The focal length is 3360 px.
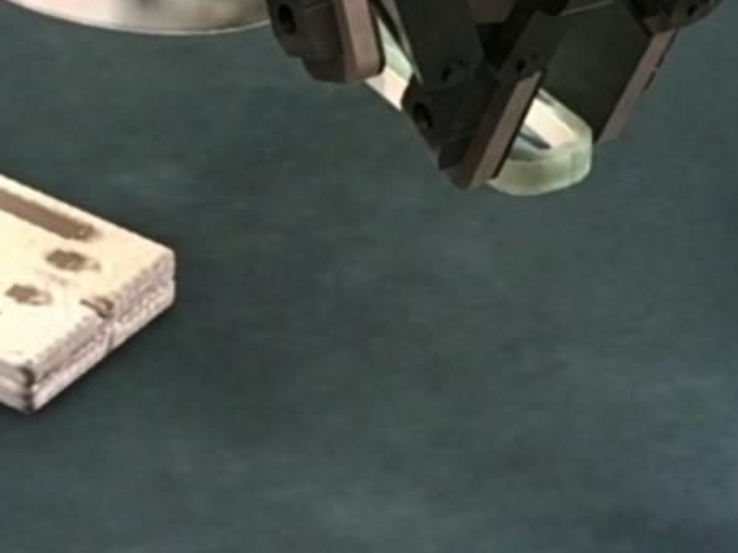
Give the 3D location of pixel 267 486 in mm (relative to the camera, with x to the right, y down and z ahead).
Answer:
(-23, 47, 762)

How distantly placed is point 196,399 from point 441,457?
0.060 m

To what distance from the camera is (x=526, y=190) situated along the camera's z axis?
63.1 cm

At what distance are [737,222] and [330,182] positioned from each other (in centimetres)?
10.4

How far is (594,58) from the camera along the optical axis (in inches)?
24.84

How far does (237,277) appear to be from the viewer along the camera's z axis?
826 mm

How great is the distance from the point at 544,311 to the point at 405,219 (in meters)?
0.049

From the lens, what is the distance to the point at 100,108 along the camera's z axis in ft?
2.897

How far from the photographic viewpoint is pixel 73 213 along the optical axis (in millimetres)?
818

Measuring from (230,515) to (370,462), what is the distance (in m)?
0.037

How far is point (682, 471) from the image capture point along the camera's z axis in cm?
77.3

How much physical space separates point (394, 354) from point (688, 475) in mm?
79

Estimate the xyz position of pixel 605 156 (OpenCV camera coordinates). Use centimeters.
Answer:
(6.2, -3.1, 87.5)

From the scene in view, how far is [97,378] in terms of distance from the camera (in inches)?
31.14

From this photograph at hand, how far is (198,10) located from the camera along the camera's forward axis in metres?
0.668

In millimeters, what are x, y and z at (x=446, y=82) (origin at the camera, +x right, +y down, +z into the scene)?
(13, -33, 580)

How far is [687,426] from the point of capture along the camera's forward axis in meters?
0.786
